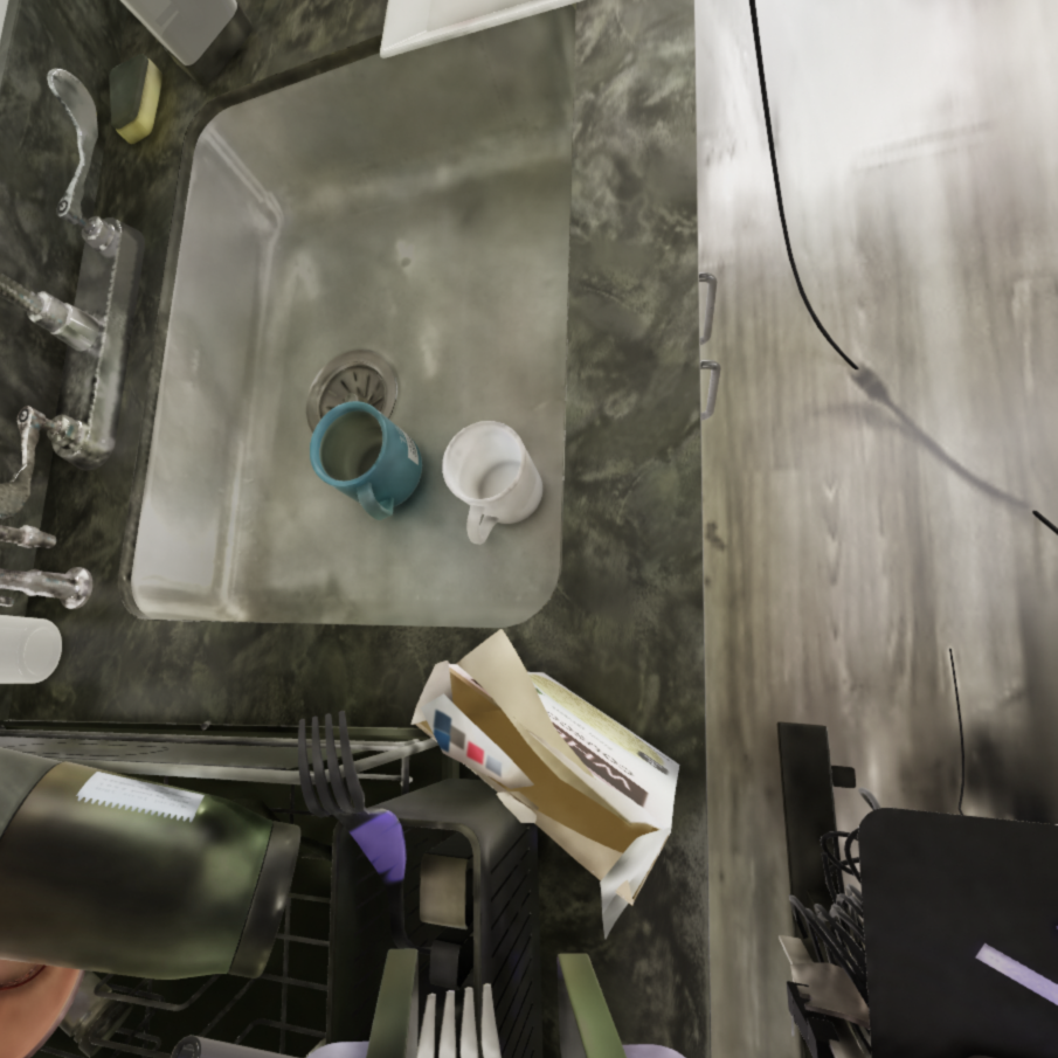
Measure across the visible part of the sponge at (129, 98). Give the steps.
Physical size ≈ 4.9 cm
Endpoints: (110, 98), (158, 98)
Apparent size = 158 − 110 = 48 px
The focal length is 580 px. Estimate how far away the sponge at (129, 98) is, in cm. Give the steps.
Distance from the camera = focal length × physical size ÷ apparent size = 580 × 4.9 ÷ 48 = 59.2 cm
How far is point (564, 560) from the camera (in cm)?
38.0
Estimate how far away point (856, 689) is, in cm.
99.7
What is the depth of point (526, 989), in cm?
26.8
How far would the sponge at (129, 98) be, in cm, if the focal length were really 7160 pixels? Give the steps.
Distance from the camera = focal length × physical size ÷ apparent size = 7160 × 4.9 ÷ 48 = 730.9 cm
